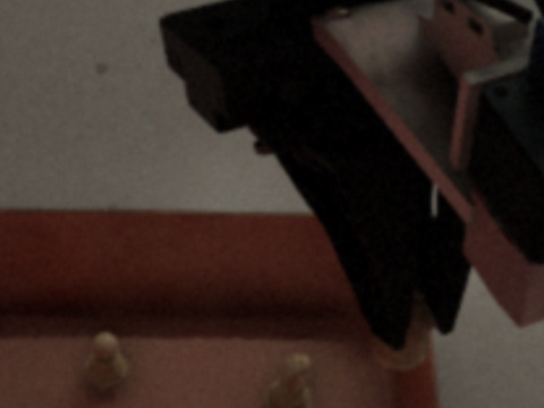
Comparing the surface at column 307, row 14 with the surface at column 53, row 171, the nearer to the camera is the surface at column 307, row 14.
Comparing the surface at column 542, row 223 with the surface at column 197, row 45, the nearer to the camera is the surface at column 542, row 223.
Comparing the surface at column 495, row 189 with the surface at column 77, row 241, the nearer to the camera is the surface at column 495, row 189.
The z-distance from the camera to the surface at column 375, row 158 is 35.1 centimetres.
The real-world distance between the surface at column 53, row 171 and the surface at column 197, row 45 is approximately 22.0 centimetres.
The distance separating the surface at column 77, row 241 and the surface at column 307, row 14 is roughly 19.1 centimetres.
